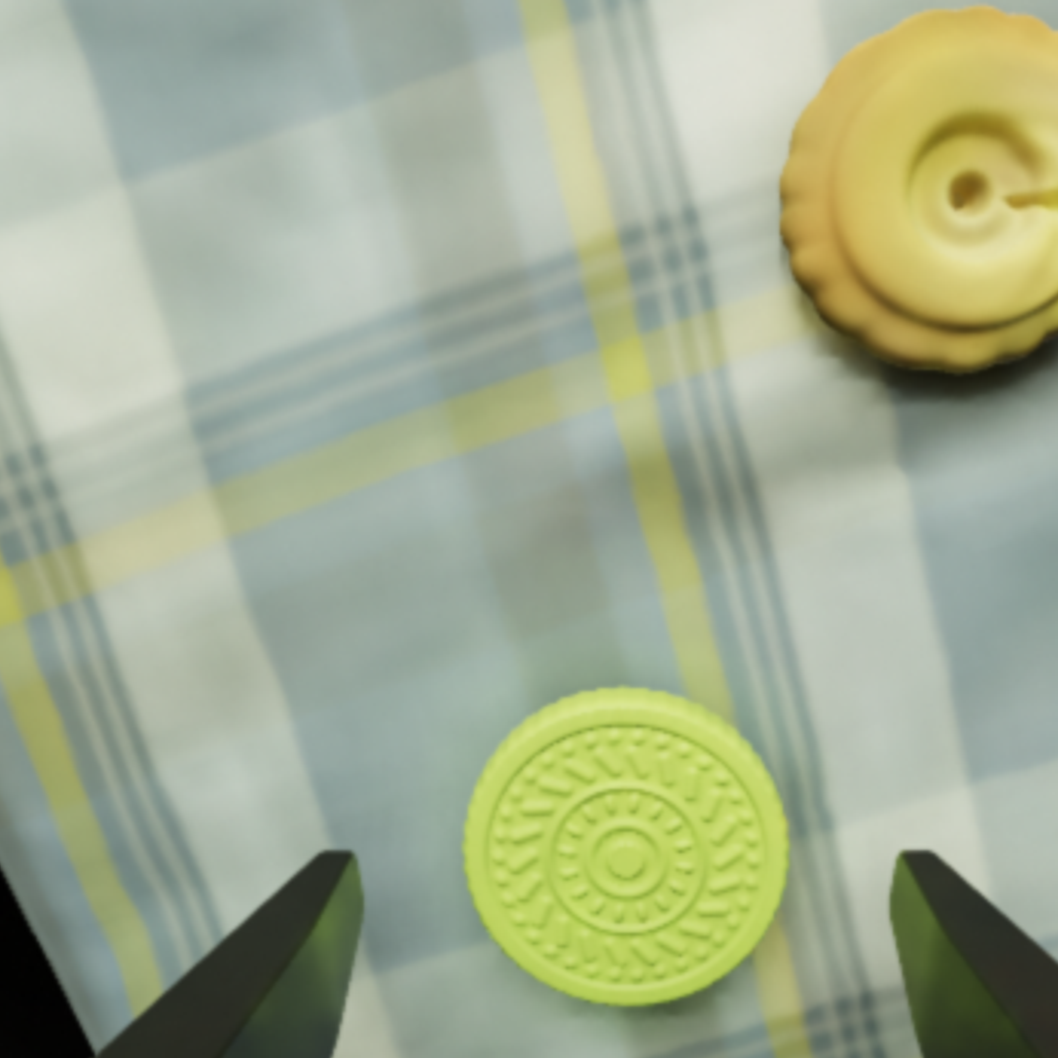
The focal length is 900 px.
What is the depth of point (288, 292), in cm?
11.4
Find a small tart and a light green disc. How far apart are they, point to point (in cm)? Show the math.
Small tart: at (906, 172), depth ≈ 10.3 cm
Light green disc: at (579, 833), depth ≈ 11.9 cm
Offset in the image plane ≈ 8.9 cm
Depth offset = 11.9 - 10.3 = 1.6 cm
Total distance = √(offset in the image plane² + depth offset²) = √(8.9² + 1.6²) = 9.0 cm
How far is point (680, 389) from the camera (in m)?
0.117
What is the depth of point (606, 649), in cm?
12.3
